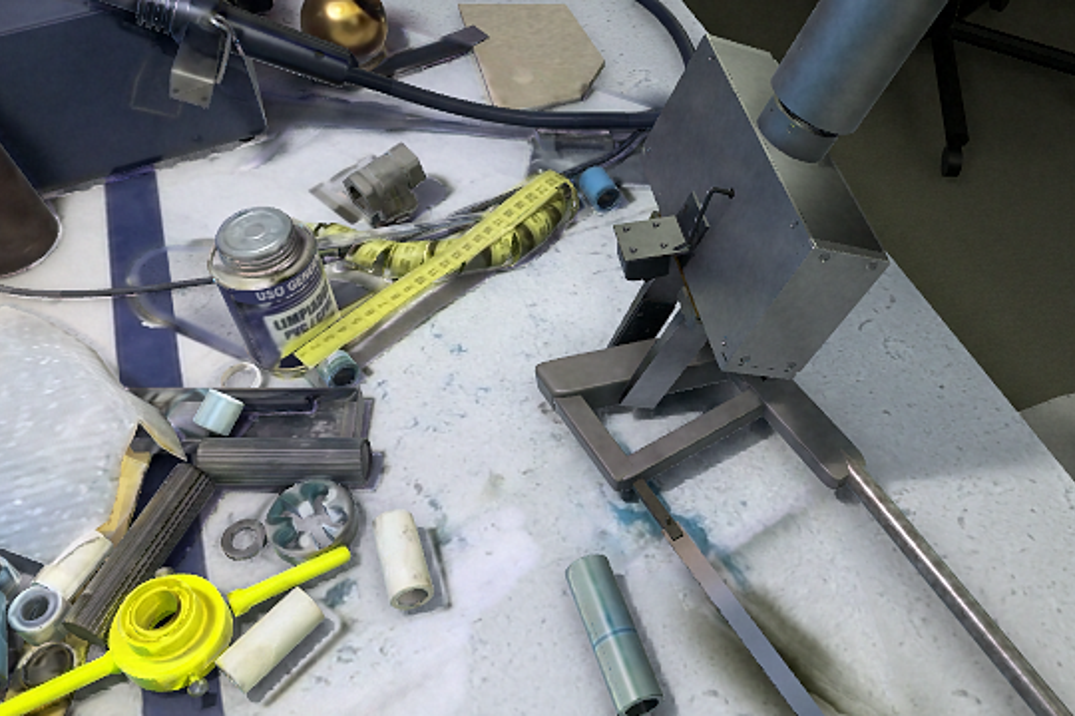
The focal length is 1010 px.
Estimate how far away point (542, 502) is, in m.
0.570
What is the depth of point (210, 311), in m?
0.678
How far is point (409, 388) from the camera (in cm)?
62.7
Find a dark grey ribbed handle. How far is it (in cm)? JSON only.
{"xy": [168, 528], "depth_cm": 54.6}
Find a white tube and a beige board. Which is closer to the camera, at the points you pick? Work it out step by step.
White tube: at (289, 629), depth: about 50.5 cm
Beige board: at (528, 66), depth: about 83.5 cm
Compare the depths: 50.5 < 83.5
Closer to the camera: white tube
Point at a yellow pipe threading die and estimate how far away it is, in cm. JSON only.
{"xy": [162, 653], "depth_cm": 49.6}
